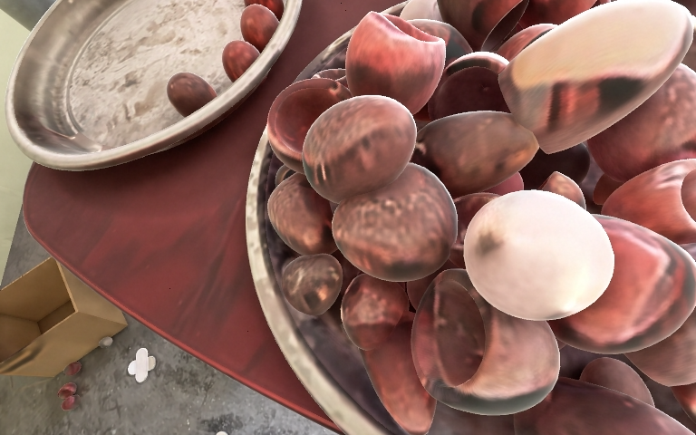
The distance between the lens and the surface at [497, 370] is 0.064 meters.
Measured point to point, the surface at [448, 103] and the surface at [352, 298] are 0.099 meters apart.
From the viewpoint of this photo, the surface at [352, 298] is 0.114 meters away.
When the surface at [448, 103] and the surface at [674, 374] are compared by camera distance, the farther is the surface at [448, 103].
From the surface at [497, 370] to the surface at [681, 329] it is 0.053 meters.
